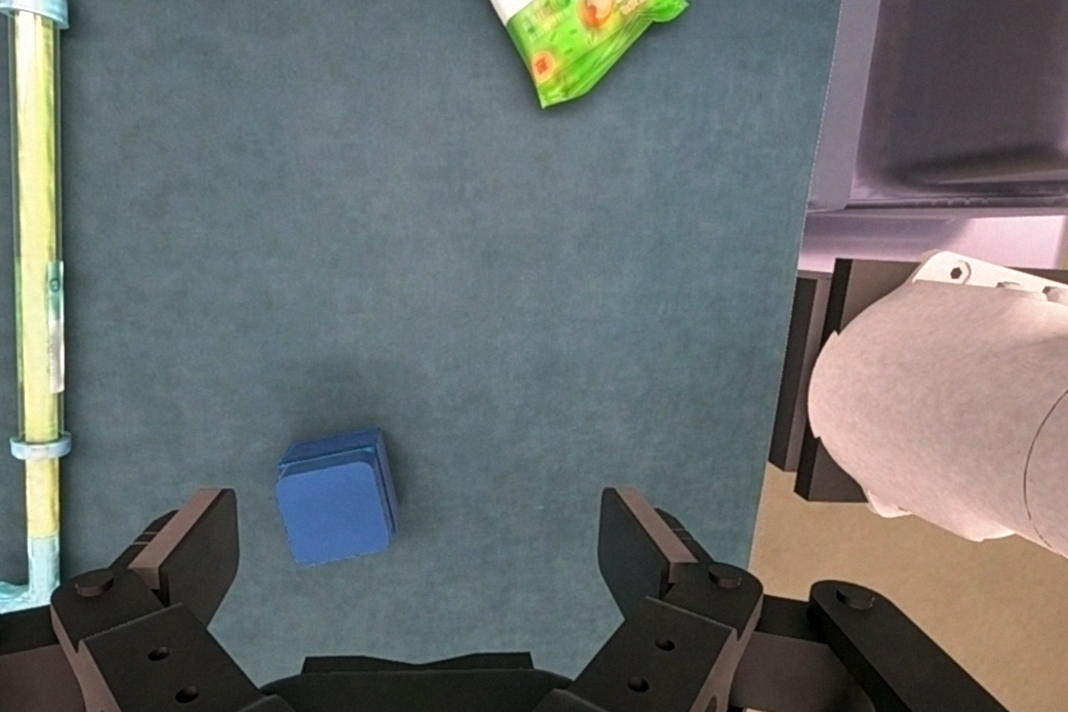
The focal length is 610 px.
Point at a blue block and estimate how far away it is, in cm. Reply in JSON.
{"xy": [353, 474], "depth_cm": 36.1}
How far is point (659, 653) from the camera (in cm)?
7.5
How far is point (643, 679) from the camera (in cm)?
7.0
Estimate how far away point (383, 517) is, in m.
0.37
